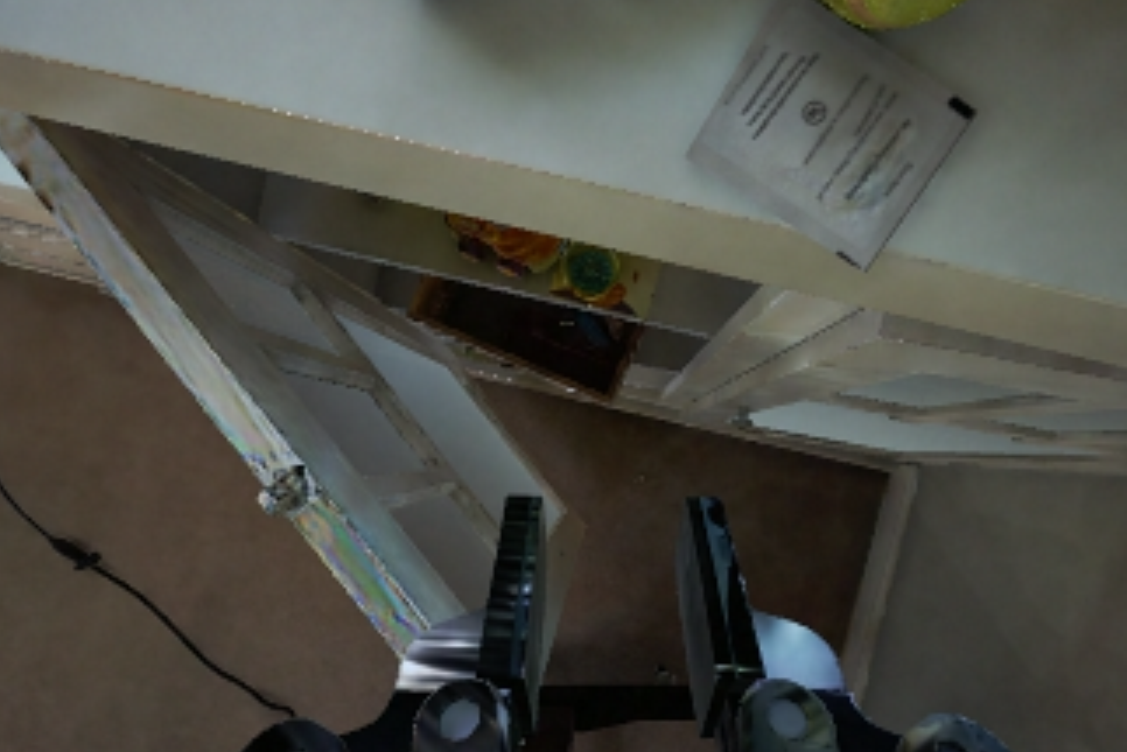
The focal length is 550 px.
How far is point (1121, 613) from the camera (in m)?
0.674
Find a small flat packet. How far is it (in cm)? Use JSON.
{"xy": [866, 166], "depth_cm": 18.3}
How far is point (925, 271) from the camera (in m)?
0.198
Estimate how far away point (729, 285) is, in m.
0.570
